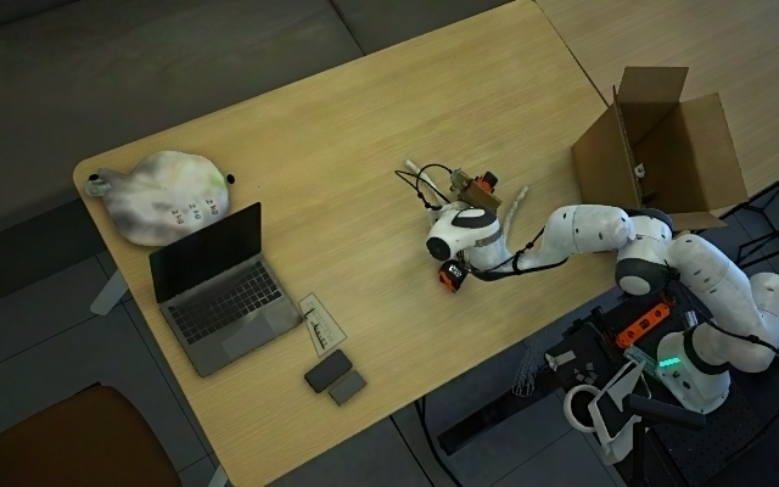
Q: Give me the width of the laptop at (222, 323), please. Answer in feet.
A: Roughly 0.9 feet.
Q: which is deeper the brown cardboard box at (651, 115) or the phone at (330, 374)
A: The brown cardboard box.
